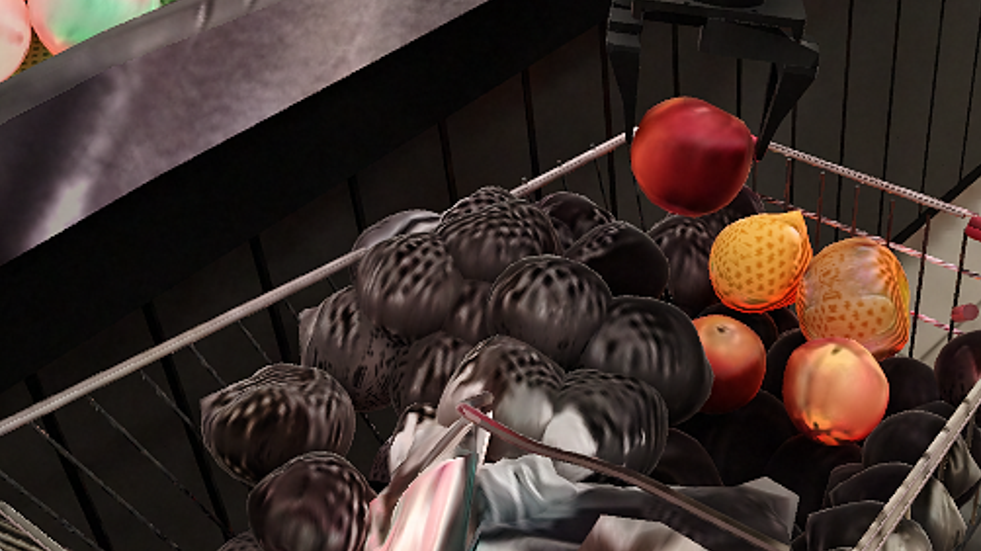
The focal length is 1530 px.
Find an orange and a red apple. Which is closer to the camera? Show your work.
Orange: at (854, 296), depth ≈ 110.9 cm
Red apple: at (698, 170), depth ≈ 92.6 cm
Compare the depths: 92.6 < 110.9
Answer: red apple
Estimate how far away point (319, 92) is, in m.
1.03
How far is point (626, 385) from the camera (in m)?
0.98
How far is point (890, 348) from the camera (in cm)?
113.2
